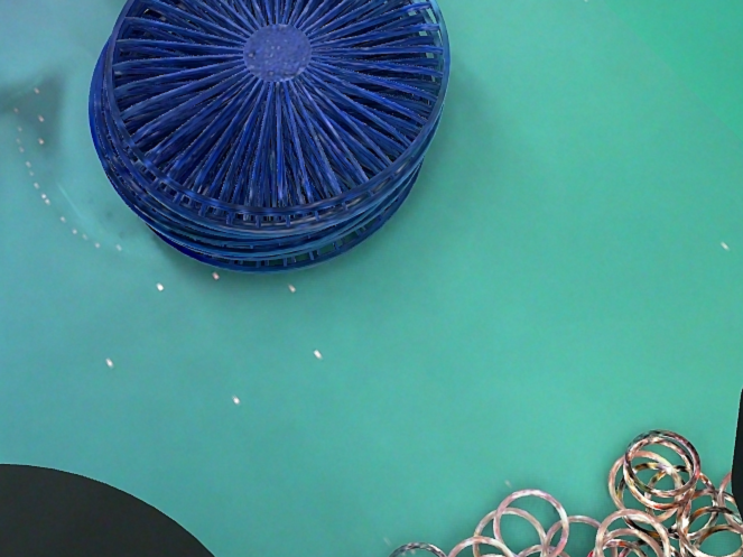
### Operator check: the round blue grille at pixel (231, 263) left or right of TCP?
left

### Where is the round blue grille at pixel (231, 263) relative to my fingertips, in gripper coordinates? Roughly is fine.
left by 8 cm, down by 4 cm, forward by 27 cm

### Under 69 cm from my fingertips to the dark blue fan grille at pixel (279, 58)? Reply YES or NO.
YES

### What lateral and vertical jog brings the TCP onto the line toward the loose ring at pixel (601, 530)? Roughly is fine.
right by 8 cm, down by 13 cm

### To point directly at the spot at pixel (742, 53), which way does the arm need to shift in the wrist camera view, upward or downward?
up

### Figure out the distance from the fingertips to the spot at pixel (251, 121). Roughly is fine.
27 cm

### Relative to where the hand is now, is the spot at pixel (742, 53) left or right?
right

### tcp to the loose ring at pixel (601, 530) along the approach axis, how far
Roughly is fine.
20 cm

